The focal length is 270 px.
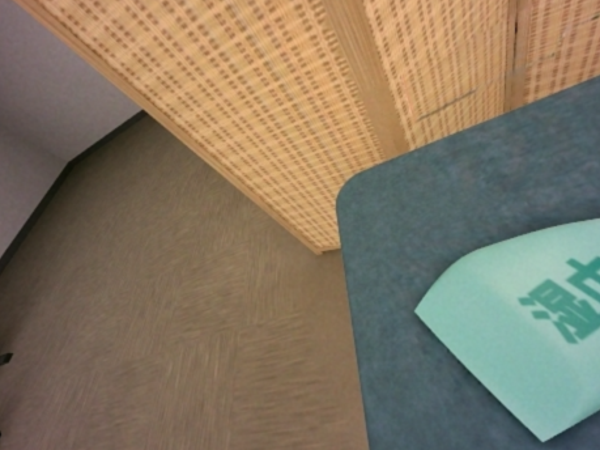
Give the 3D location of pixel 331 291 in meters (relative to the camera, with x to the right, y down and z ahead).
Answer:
(0.140, 0.275, 1.095)

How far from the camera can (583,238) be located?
13.3cm

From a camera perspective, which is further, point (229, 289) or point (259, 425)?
point (229, 289)

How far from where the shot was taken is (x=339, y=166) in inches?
28.63

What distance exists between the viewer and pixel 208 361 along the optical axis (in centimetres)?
129.2

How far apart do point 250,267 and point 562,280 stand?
1.387m

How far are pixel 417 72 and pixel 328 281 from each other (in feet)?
2.699

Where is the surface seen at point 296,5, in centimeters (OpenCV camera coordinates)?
(-0.2, -35.2, 43.4)

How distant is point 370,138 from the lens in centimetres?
62.6

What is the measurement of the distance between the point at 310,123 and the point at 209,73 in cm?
22.0

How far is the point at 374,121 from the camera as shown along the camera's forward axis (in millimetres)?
580

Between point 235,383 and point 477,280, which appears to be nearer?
point 477,280

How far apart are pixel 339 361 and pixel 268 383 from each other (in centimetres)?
31.1

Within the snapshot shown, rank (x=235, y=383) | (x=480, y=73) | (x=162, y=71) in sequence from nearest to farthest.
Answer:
(x=162, y=71) < (x=480, y=73) < (x=235, y=383)

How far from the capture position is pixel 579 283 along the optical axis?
125 millimetres

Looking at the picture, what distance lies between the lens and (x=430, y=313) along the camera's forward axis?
0.578 feet

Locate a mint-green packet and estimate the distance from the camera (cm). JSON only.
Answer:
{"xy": [503, 300], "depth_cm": 14.3}

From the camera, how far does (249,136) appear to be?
689 millimetres
